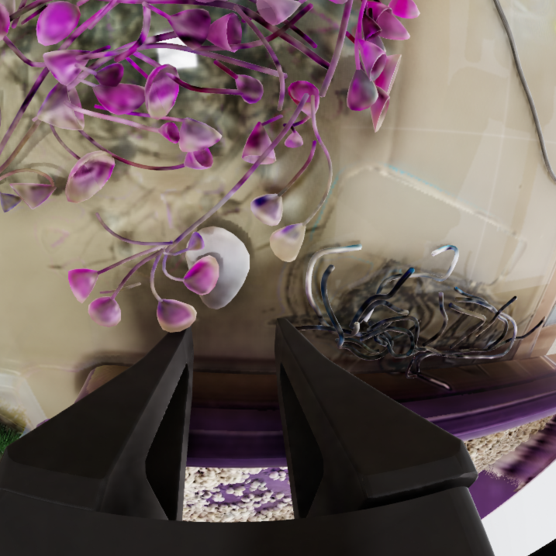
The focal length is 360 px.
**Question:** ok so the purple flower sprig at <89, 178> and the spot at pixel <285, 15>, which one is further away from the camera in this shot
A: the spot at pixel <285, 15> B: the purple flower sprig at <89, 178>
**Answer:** B

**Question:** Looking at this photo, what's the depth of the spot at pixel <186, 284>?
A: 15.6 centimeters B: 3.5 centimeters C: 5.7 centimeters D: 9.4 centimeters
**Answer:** D

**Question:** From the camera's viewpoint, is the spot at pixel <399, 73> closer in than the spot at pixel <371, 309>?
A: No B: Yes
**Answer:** B

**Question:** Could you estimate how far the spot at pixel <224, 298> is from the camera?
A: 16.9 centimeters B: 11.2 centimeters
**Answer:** B

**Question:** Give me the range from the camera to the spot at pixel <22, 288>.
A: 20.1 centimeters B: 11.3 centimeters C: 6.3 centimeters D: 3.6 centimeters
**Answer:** B

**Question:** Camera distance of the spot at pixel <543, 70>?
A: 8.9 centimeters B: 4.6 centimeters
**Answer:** A

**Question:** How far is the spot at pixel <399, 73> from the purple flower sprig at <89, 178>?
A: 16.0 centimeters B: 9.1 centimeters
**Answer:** B

